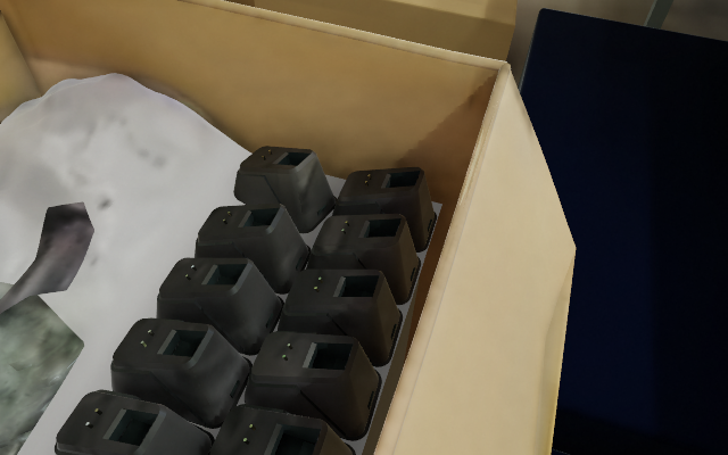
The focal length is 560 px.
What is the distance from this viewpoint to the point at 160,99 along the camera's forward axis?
1.322 feet

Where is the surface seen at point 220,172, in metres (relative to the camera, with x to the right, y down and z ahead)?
(-0.103, -0.039, 0.403)

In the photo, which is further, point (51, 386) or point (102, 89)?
point (102, 89)

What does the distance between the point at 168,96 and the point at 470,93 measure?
221 millimetres

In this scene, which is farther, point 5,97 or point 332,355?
point 5,97

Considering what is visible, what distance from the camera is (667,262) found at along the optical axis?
795 mm

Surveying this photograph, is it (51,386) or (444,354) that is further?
(51,386)

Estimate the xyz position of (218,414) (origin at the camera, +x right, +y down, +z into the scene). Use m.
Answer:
(-0.073, 0.094, 0.285)

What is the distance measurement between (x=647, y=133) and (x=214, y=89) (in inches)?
33.21

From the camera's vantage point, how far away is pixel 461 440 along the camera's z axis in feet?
0.726

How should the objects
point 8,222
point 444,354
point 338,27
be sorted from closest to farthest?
point 444,354
point 338,27
point 8,222

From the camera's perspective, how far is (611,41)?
1188 millimetres

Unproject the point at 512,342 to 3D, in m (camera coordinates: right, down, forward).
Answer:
(0.075, 0.058, 0.285)

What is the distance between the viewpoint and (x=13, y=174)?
14.96 inches

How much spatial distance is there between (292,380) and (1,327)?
0.532 feet

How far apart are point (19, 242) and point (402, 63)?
0.845 feet

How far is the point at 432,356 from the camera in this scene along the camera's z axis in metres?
0.208

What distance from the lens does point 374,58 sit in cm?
34.1

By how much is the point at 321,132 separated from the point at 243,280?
5.57 inches

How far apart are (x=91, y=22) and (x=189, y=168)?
0.390 ft

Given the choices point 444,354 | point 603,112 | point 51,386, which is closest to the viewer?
point 444,354

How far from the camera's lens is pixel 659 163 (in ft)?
3.067

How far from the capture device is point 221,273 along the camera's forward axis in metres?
0.315
